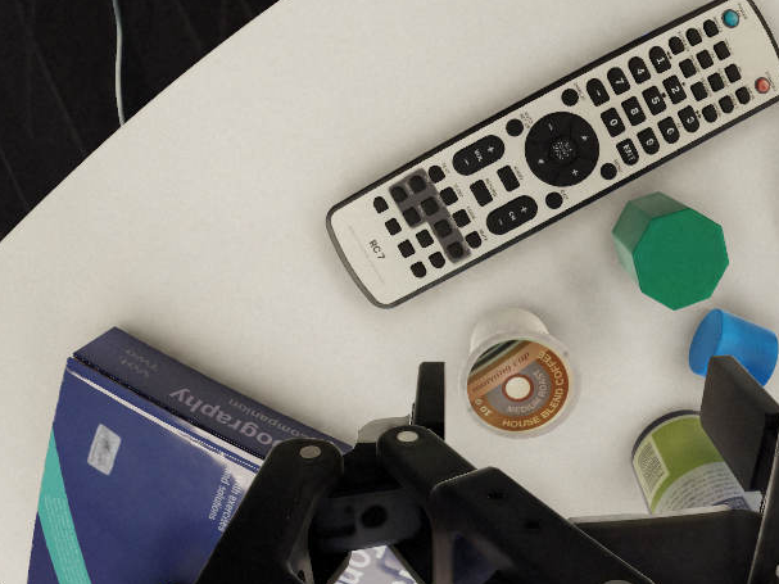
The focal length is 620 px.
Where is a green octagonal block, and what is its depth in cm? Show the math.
Pixel: (646, 235)
Edge pixels: (643, 293), (691, 209)
Apparent span = sqrt((691 - 643)^2 + (293 - 209)^2) = 97 px
True span: about 3.7 cm
Depth = focal length * true span / apparent span = 620 * 3.7 / 97 = 23.6 cm
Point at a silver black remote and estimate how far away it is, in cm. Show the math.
Pixel: (528, 146)
Edge pixels: (528, 95), (587, 205)
Apparent span = sqrt((587 - 528)^2 + (205 - 95)^2) = 125 px
True span: about 5.0 cm
Depth = focal length * true span / apparent span = 620 * 5.0 / 125 = 24.8 cm
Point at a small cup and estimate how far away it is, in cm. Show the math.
Pixel: (519, 377)
Edge pixels: (472, 420), (555, 337)
Apparent span = sqrt((555 - 472)^2 + (420 - 337)^2) = 117 px
True span: about 4.7 cm
Depth = focal length * true span / apparent span = 620 * 4.7 / 117 = 24.9 cm
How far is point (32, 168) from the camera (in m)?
1.05
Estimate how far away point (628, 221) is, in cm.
25.2
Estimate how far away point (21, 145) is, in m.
1.04
